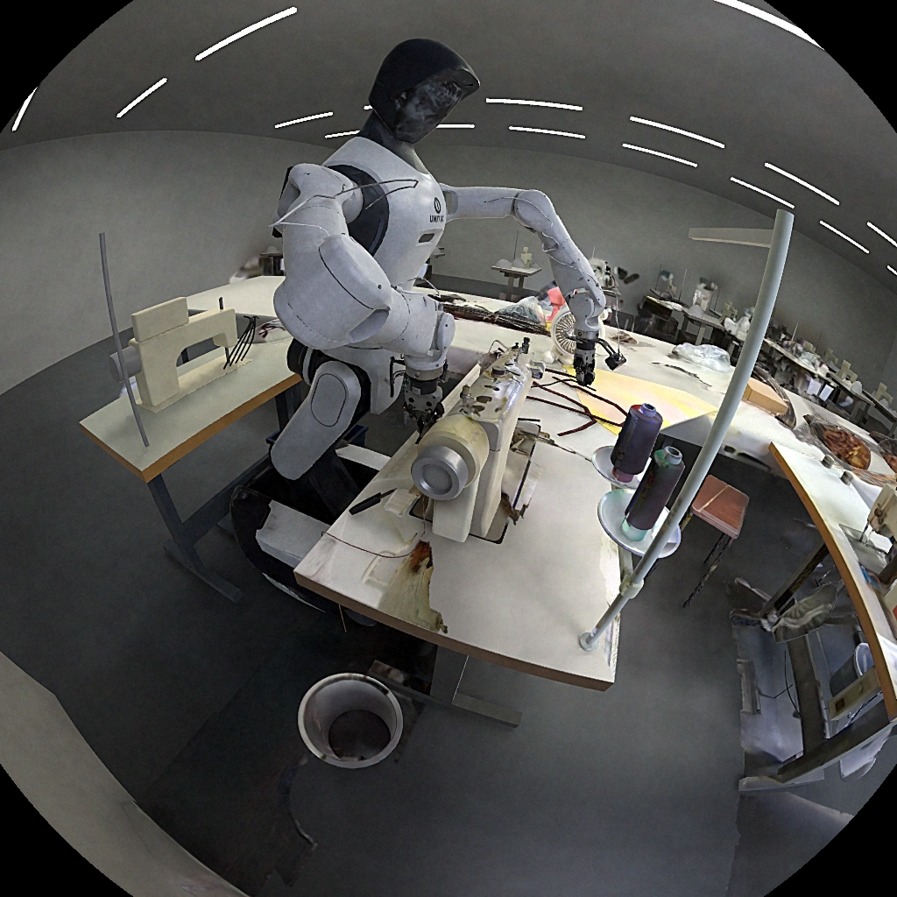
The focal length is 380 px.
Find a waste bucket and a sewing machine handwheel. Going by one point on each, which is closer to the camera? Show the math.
Waste bucket: at (352, 709), depth: about 92.4 cm
Sewing machine handwheel: at (446, 465), depth: about 50.6 cm
Depths: 50.6 < 92.4
Answer: sewing machine handwheel
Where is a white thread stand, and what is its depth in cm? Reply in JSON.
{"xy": [665, 539], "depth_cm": 35.6}
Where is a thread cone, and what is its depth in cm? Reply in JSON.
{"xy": [625, 448], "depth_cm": 53.6}
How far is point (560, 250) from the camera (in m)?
0.886
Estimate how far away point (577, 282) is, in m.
0.913
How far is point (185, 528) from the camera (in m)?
1.135
